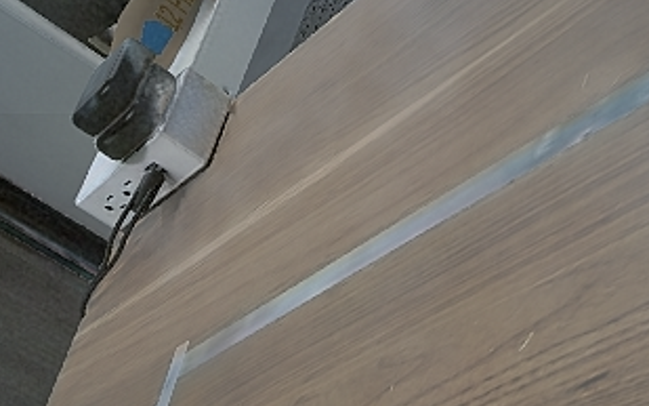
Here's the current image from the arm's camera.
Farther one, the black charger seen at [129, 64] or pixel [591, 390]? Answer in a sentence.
The black charger seen at [129, 64] is deeper.
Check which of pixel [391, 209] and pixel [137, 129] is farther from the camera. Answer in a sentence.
The more distant is pixel [137, 129].
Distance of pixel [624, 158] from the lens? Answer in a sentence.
It's roughly 494 mm from the lens.
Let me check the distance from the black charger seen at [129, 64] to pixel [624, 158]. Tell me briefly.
approx 504 mm
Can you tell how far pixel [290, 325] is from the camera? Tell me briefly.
665 mm or so.
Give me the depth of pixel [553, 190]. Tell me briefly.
Somewhere near 525 mm.
